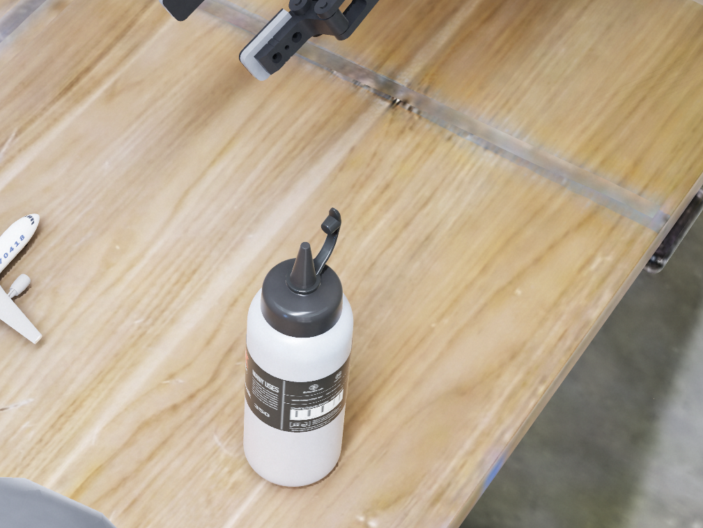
line length the white toy airplane @ [17, 236] to the white bottle @ [308, 392]: 0.27 m.
the spot at [569, 179] observed depth: 1.41 m.
the white toy airplane @ [17, 236] depth (from camera): 1.31 m.
depth of the white bottle @ [308, 392]: 1.15 m.
distance from camera to the spot at [458, 185]: 1.40 m.
distance from the spot at [458, 185] to the spot at [362, 79]: 0.12 m.
